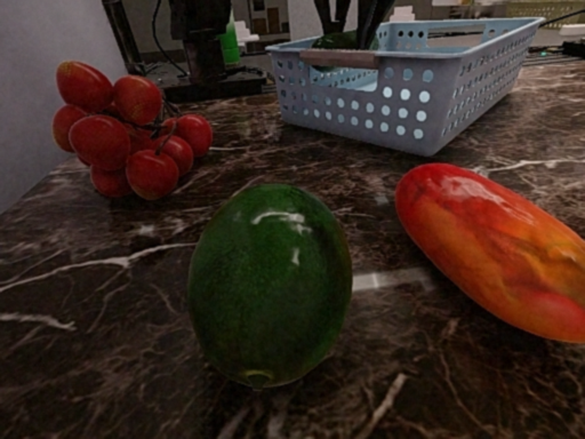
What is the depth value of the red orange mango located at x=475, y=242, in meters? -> 0.120
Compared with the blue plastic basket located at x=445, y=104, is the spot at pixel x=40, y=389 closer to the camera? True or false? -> true
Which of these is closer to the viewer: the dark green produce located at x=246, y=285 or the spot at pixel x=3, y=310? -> dark green produce located at x=246, y=285
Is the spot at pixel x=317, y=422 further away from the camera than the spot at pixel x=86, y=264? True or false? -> false
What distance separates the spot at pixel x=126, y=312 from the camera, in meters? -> 0.149
